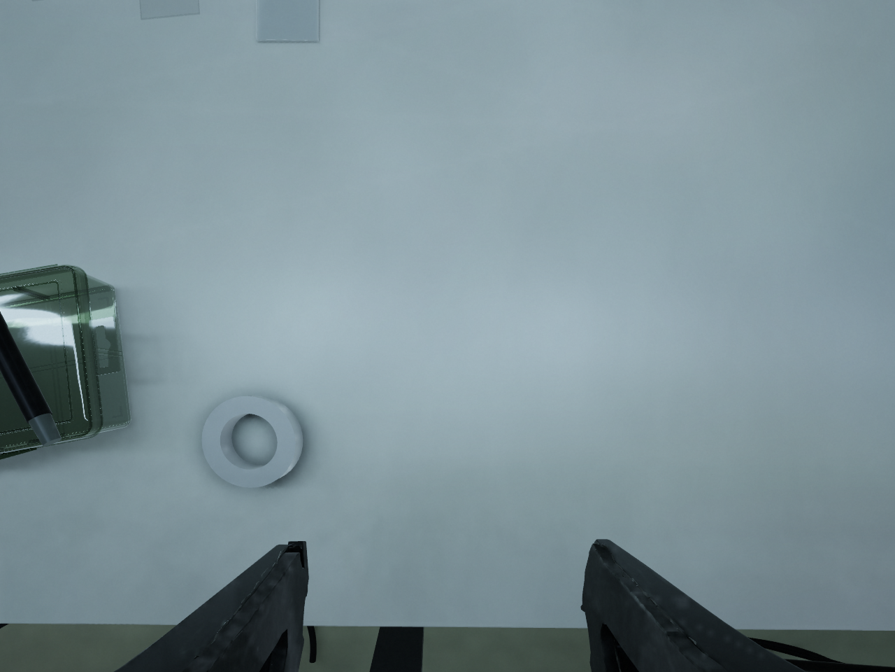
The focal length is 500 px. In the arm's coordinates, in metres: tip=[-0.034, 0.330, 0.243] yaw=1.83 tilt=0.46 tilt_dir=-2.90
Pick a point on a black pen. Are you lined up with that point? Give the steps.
Black pen: pixel (22, 390)
Spot straight below the gripper: (436, 434)
Error right in the image ~ -0.256 m
Error up in the image ~ 0.033 m
Image right, in the arm's axes = (cos(yaw), sin(yaw)) = (cos(1.83), sin(1.83)) = (-0.256, 0.967)
Image up, in the arm's axes = (-sin(yaw), cos(yaw)) = (-0.967, -0.256)
Move = error right * image right + error up * image up = -0.256 * (-0.256, 0.967) + 0.033 * (-0.967, -0.256) = (0.034, -0.256) m
Goal = tip + move = (-0.034, 0.330) + (0.034, -0.256) = (0.000, 0.074) m
Distance to move = sqrt(0.034**2 + (-0.256)**2) = 0.258 m
Lined up (within 0.02 m)? 0.258 >= 0.02, so no
